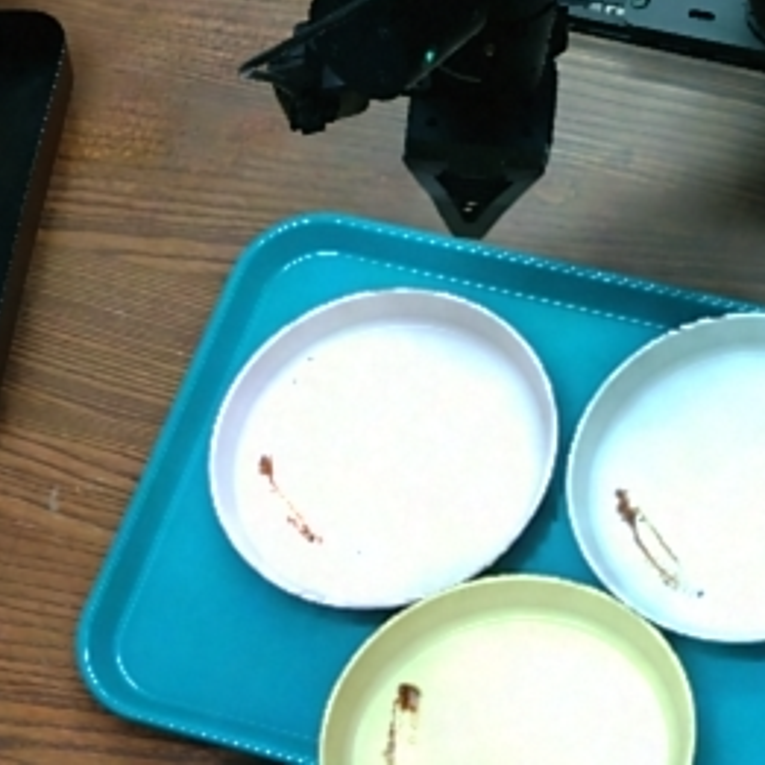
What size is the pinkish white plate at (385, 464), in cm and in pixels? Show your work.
True span: about 18.3 cm
Edge pixels: (211, 449), (556, 449)
Apparent span = 556 - 211 = 345 px
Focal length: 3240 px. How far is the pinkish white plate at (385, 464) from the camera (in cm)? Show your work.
Depth = focal length * true span / apparent span = 3240 * 18.3 / 345 = 171.9 cm
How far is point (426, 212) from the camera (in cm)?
179.3
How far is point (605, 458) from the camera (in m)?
1.686
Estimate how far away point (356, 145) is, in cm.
182.4
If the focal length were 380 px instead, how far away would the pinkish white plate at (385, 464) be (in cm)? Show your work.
Depth = focal length * true span / apparent span = 380 * 18.3 / 345 = 20.2 cm
